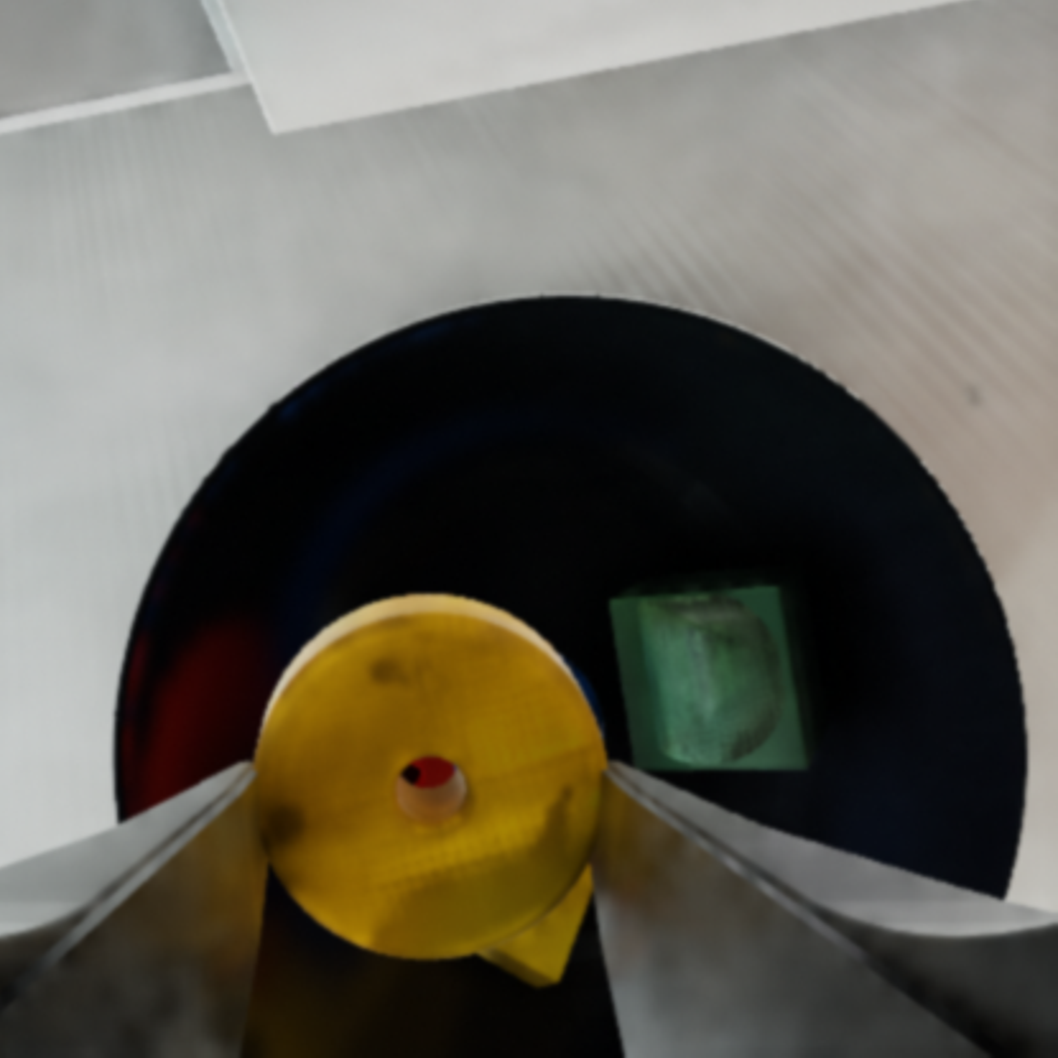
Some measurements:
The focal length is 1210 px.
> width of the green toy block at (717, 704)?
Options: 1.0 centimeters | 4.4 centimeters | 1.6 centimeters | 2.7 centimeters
4.4 centimeters
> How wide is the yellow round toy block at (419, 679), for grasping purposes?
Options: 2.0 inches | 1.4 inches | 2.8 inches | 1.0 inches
1.4 inches
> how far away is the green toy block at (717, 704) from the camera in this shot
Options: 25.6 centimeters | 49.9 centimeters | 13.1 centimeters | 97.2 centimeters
25.6 centimeters
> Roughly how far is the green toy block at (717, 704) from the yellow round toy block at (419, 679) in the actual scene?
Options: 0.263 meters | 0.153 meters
0.153 meters
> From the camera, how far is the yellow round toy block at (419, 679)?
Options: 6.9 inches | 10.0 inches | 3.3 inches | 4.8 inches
4.8 inches
